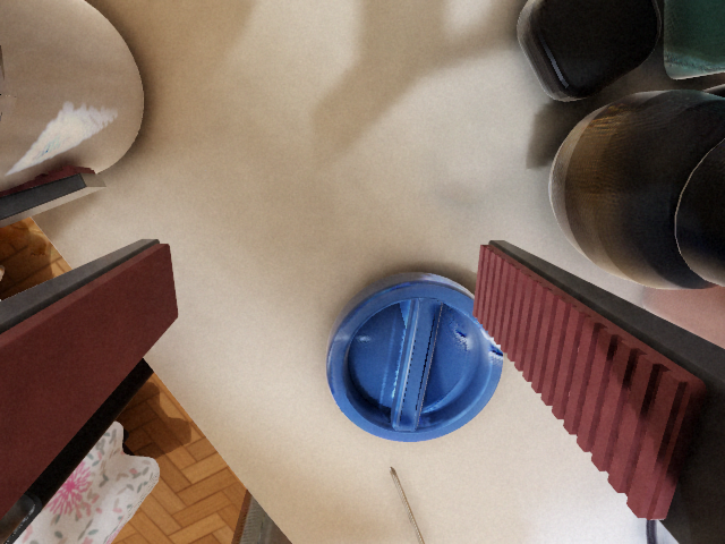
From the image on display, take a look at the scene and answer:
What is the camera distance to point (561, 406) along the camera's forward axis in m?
0.07

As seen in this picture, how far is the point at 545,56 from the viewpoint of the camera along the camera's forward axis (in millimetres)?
158

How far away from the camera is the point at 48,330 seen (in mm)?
61

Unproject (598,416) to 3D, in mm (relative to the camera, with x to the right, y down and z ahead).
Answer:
(37, 23, 64)

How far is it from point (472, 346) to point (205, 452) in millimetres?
1418

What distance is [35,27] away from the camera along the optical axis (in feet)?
0.34

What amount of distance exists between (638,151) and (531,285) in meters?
0.08

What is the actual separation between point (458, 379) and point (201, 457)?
1.42 metres

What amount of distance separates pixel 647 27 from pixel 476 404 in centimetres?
17.4

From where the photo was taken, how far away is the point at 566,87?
161 millimetres

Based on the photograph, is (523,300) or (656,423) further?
(523,300)

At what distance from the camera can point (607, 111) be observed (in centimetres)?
14.7

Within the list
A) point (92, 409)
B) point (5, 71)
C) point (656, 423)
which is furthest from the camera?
point (5, 71)

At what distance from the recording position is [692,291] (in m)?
0.18

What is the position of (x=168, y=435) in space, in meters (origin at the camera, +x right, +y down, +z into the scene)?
(-0.639, 0.538, 1.336)

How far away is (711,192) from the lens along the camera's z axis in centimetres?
10.6

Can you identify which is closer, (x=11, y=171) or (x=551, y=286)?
(x=551, y=286)
